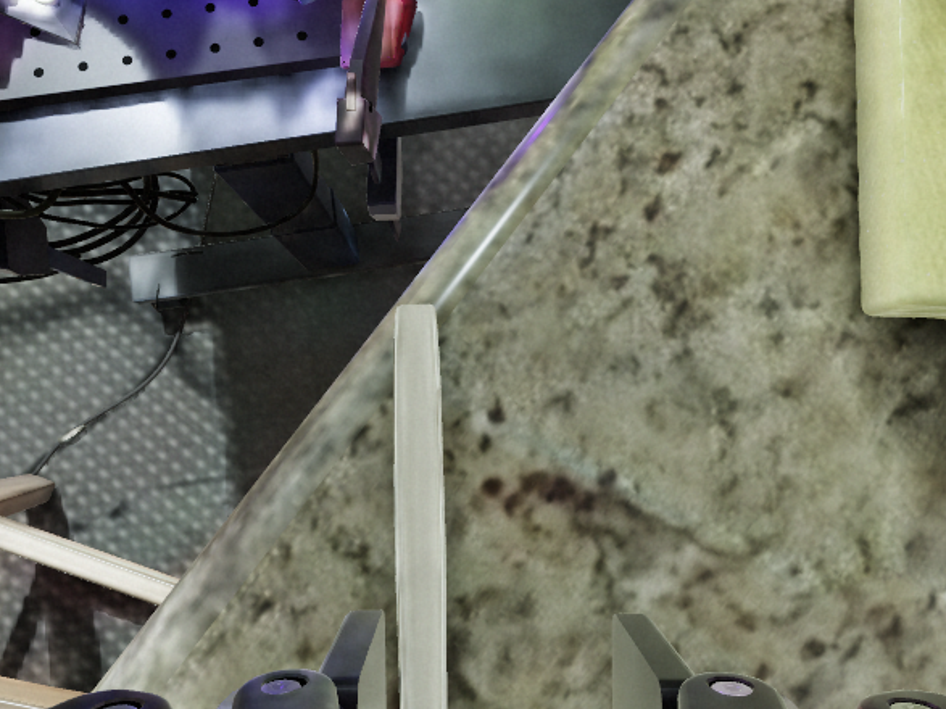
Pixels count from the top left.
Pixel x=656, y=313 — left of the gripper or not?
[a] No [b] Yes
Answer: [a]
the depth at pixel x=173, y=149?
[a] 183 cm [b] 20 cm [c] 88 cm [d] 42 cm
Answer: [d]
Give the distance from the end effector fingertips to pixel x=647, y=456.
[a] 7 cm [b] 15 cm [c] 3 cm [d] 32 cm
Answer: [a]
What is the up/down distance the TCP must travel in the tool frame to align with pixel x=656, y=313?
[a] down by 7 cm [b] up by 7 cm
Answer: [b]
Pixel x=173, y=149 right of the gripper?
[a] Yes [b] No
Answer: [b]
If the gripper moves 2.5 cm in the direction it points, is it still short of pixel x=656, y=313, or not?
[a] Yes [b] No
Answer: [a]
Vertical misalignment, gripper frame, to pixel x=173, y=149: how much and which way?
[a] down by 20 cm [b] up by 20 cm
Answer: [b]
